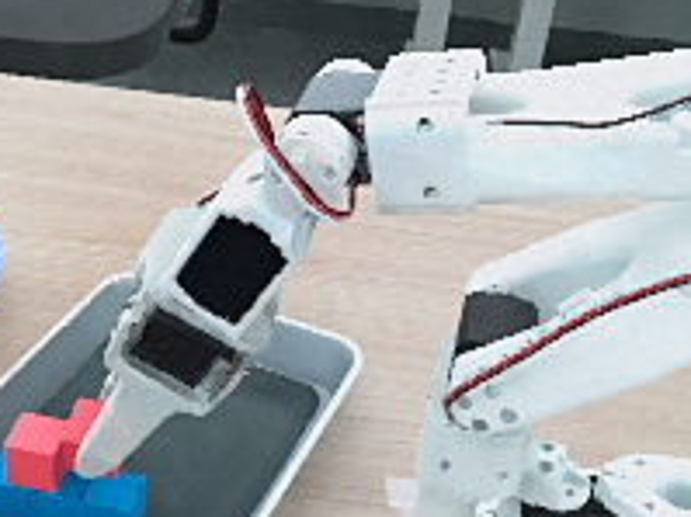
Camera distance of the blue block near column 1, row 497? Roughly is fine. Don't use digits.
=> forty-five centimetres
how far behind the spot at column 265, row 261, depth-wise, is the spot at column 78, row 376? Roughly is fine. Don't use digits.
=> nineteen centimetres
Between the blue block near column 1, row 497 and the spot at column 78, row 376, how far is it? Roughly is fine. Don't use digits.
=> ten centimetres
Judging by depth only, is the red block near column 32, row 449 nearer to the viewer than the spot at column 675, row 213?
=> nope
